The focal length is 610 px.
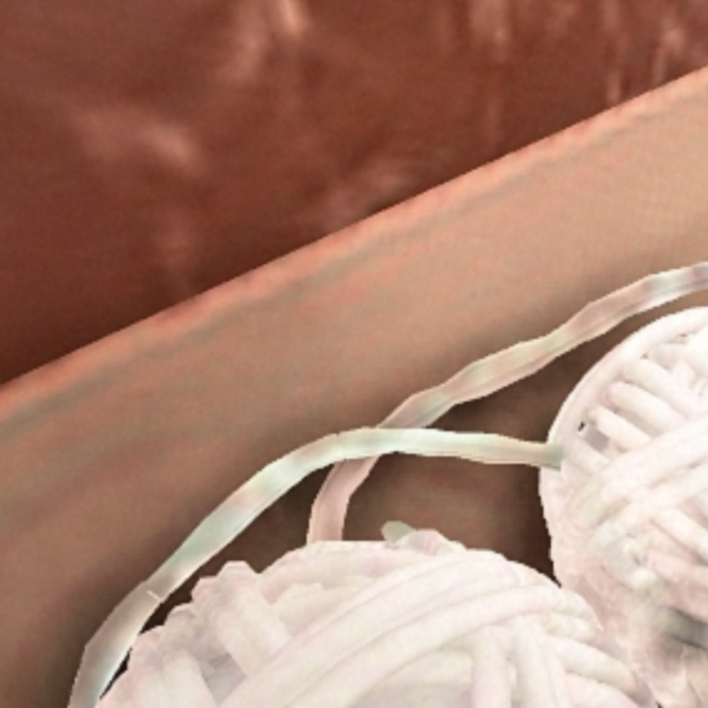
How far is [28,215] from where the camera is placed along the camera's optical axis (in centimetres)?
11.8

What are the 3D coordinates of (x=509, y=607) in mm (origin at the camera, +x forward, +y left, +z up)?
(58, -16, -27)

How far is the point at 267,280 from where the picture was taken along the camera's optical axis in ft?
0.35

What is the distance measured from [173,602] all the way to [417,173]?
102 millimetres

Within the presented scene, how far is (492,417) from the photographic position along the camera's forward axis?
0.12 metres

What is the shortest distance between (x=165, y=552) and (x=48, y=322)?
1.87 inches

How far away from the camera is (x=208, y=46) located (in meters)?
0.12

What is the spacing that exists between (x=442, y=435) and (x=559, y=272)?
0.150 feet

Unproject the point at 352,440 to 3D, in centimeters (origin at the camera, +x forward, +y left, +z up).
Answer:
(9.9, -0.1, -1.5)

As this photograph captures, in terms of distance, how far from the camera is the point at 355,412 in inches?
4.31

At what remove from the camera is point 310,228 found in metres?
0.14

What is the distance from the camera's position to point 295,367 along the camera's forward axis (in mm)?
107

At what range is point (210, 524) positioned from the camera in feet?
0.32

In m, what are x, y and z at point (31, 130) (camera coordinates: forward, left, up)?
(0.115, 0.045, 0.028)

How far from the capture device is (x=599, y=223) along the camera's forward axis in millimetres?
128
